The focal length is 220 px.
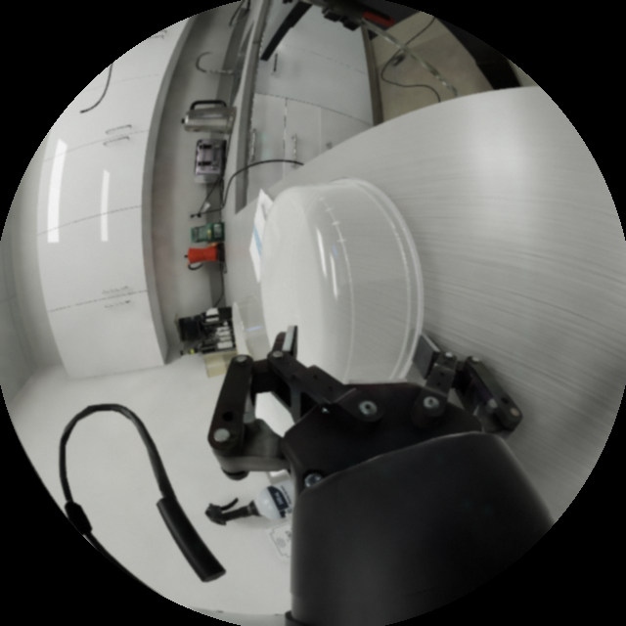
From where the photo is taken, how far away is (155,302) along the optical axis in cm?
115.1

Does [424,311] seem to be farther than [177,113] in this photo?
No

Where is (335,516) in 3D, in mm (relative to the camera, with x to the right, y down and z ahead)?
(5, 42, 31)

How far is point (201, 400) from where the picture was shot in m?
0.895

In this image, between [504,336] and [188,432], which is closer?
[504,336]

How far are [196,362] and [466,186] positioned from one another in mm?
1432

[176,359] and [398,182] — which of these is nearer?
[398,182]

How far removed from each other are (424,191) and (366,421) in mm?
158

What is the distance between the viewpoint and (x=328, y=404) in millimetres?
77

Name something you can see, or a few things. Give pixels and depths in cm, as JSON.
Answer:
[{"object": "spray bottle", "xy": [267, 502], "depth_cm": 38.7}, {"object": "drawer", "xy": [265, 118], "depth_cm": 72.2}]

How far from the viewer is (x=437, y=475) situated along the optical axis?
30mm

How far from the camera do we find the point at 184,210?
3.866 ft

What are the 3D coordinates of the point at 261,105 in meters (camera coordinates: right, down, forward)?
(-0.238, -0.965, 0.684)

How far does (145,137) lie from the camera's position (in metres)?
0.690

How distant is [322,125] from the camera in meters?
0.850

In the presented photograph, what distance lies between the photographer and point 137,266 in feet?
3.023

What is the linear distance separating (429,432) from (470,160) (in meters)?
0.157

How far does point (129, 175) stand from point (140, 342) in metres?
0.967
